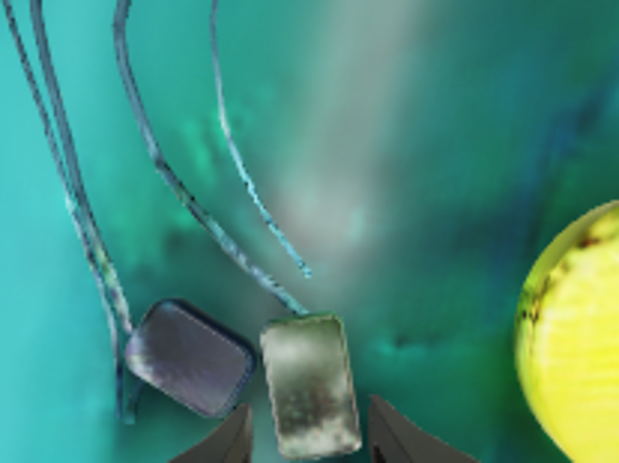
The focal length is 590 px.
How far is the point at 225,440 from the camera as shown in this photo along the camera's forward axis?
0.432 ft

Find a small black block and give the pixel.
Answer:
[216, 368]

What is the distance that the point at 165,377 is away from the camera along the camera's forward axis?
17.4cm

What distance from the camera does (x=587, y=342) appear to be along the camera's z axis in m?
0.159

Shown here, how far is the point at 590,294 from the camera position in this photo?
0.525 feet

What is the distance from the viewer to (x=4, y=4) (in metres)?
0.188

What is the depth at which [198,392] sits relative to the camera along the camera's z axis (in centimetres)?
17.4
